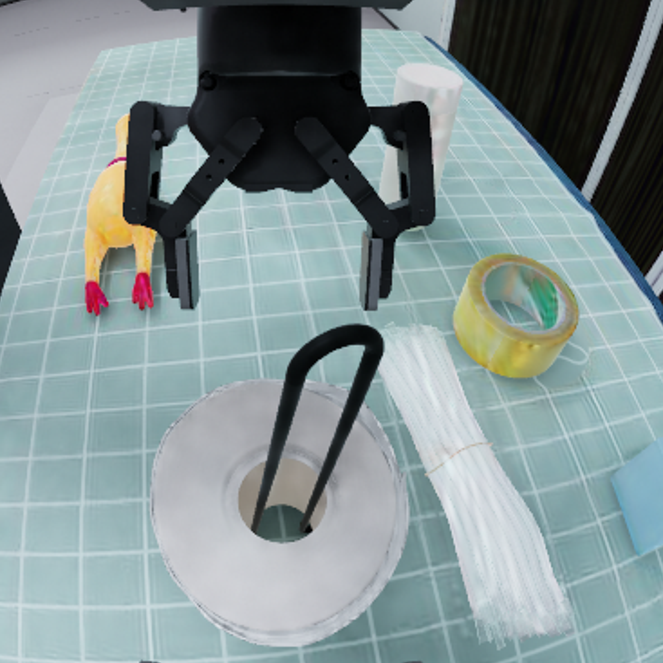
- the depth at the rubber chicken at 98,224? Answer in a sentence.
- The distance between the lens and the rubber chicken at 98,224 is 0.427 metres.
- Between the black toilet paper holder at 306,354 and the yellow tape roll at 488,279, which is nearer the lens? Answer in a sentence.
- In this photo, of the yellow tape roll at 488,279 and the black toilet paper holder at 306,354, the one closer to the camera is the black toilet paper holder.
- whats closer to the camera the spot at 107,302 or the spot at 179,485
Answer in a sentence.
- Looking at the spot at 107,302 and the spot at 179,485, what sits nearer the lens is the spot at 179,485.
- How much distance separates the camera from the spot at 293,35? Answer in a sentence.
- The depth of the spot at 293,35 is 0.168 metres.
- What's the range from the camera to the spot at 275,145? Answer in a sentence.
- The spot at 275,145 sits 0.210 metres from the camera.
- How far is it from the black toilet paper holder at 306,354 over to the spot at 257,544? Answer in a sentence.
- Measured in 3D, the distance from the black toilet paper holder at 306,354 to the spot at 257,544 is 0.133 metres.
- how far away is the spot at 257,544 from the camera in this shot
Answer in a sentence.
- Looking through the camera, the spot at 257,544 is about 0.204 metres away.
